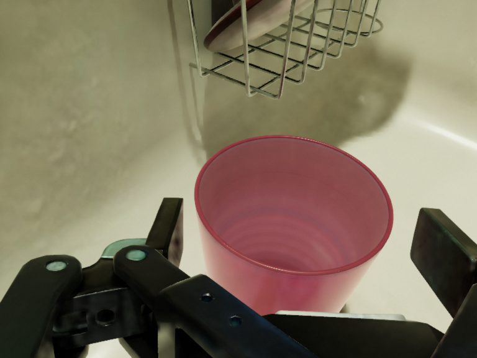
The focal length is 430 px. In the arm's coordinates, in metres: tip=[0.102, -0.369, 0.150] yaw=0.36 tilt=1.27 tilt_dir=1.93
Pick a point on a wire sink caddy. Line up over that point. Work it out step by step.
Wire sink caddy: at (293, 5)
Spot straight below the gripper: (271, 319)
Gap right in the picture ≈ -0.003 m
Gap up in the picture ≈ 0.064 m
Picture right, in the arm's axes = (cos(yaw), sin(yaw)) = (cos(0.36), sin(0.36)) = (0.936, 0.352)
Picture up, in the arm's axes = (-sin(yaw), cos(yaw)) = (-0.352, 0.936)
Move = gap right × picture right + gap up × picture up = -0.003 × (0.936, 0.352) + 0.064 × (-0.352, 0.936) = (-0.025, 0.059) m
New position = tip + move = (0.102, -0.369) + (-0.025, 0.059) = (0.077, -0.310) m
Length of the move = √((-0.025)² + 0.059²) = 0.064 m
Lined up before moving (within 0.02 m)? 0.064 ≥ 0.02, so no
